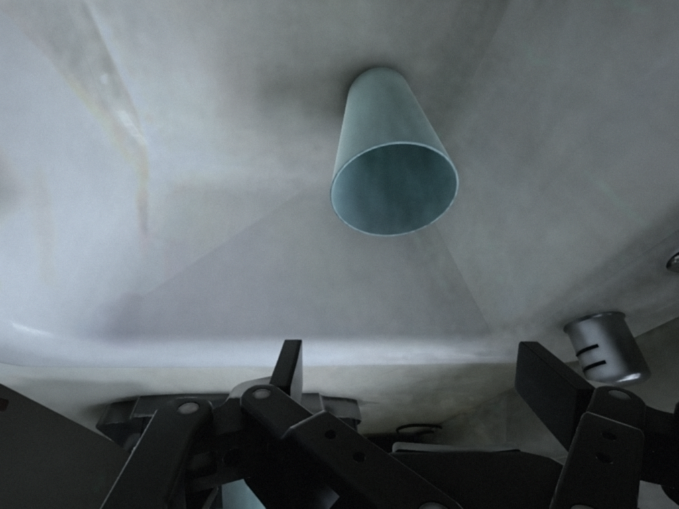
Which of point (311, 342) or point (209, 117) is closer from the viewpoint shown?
point (311, 342)

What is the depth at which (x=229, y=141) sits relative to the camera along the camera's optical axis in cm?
36.9

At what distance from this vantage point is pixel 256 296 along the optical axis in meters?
0.335

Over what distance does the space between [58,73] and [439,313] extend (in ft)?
1.183

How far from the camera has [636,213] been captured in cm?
22.4

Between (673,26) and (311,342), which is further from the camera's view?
(311,342)

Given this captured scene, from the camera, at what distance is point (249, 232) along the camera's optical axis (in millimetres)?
361

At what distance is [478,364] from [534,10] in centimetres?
34.4

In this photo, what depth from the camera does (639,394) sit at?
37.3 cm

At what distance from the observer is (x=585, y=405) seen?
11.2 cm

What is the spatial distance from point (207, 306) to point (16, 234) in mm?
137

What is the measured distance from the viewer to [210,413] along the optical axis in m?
0.099

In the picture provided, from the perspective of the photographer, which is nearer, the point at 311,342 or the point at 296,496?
the point at 296,496

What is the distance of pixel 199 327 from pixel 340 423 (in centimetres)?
25.6

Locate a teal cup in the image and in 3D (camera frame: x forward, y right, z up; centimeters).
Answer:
(392,154), at (34.1, 4.8, 9.1)

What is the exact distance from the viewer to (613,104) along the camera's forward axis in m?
0.224

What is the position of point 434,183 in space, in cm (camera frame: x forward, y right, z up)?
(29.4, 7.4, 5.5)

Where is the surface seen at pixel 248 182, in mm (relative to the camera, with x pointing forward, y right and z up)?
(383, -92, 73)
